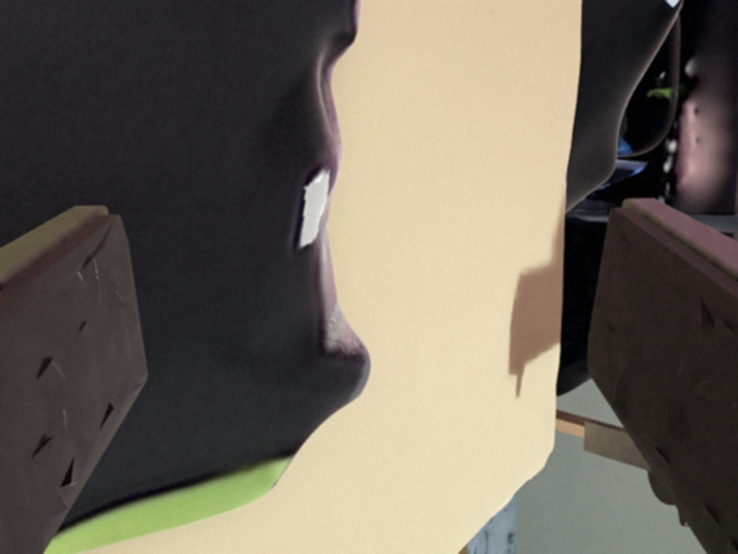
- Give the depth of the spot at pixel 256,361 relative to the camera.
- 23.5 centimetres
- Is the gap between the camera and the spot at pixel 617,256 smaller than 10 centimetres? Write 1 for yes and 0 for no.
- 1
- How far is the spot at pixel 173,138 from the spot at pixel 525,282?
- 38.9 centimetres
- Depth to the spot at pixel 273,395, please.
- 24.7 centimetres
- Distance from the spot at pixel 503,46 to the spot at pixel 680,356?
- 43.0 centimetres
- How far does the spot at pixel 173,138 lie from the point of view of this shot?
- 19.3 centimetres
- closest to cam between the spot at pixel 503,46 and the spot at pixel 525,282?
- the spot at pixel 503,46
- For the log: distance between the spot at pixel 617,256 and the spot at pixel 273,395?
- 19.2 centimetres
